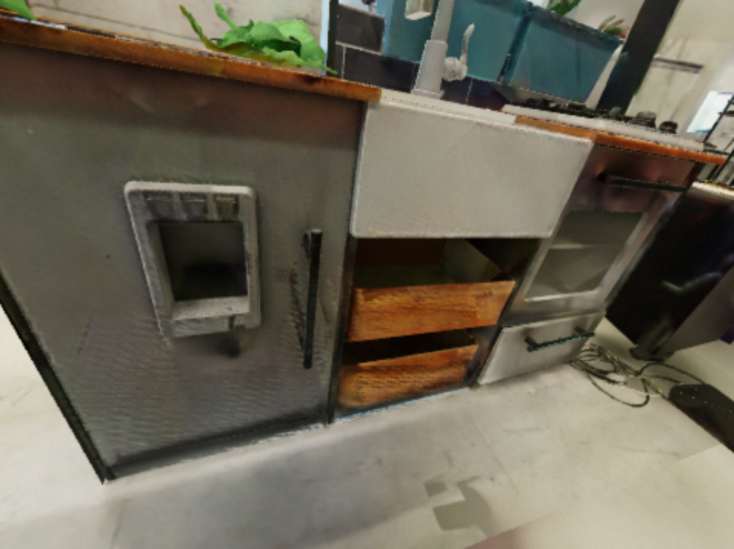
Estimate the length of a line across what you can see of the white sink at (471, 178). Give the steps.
Real size ≈ 15.1 cm
Edges: (465, 236), (479, 120)
Apparent size = √((479 - 465)² + (236 - 120)²) = 117 px
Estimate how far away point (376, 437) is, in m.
0.60
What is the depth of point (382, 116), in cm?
32.0
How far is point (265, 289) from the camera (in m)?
0.39
